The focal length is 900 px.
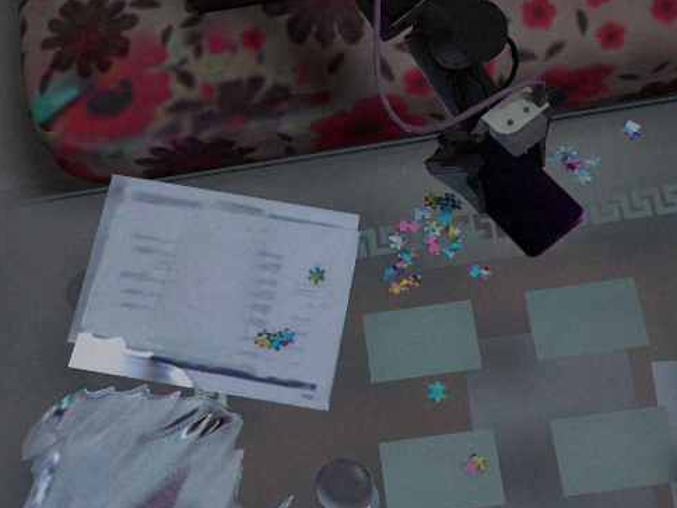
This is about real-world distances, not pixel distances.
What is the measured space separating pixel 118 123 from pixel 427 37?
50.2cm

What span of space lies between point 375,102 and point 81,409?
55.6 centimetres

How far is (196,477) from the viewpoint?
919 millimetres

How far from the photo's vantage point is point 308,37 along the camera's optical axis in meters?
1.193

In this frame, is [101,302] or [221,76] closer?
[101,302]

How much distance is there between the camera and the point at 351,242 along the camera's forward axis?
1.041m

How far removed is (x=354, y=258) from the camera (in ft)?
3.390

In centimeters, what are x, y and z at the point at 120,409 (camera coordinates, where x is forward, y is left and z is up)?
(95.4, 23.0, -16.5)

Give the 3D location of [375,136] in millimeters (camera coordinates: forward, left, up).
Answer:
(1308, -54, 171)

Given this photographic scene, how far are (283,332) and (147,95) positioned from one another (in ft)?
1.327

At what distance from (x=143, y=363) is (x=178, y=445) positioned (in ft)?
0.408

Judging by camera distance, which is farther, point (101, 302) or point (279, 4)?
point (279, 4)

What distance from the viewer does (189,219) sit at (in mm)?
1074

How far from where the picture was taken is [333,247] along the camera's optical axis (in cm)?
104.1

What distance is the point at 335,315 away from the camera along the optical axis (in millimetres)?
1010

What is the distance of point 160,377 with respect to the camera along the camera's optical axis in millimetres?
1004

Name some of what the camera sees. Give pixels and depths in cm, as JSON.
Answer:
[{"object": "white printed paper sheet", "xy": [239, 270], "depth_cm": 104.3}]

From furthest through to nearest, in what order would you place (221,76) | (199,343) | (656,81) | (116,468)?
(656,81), (221,76), (199,343), (116,468)
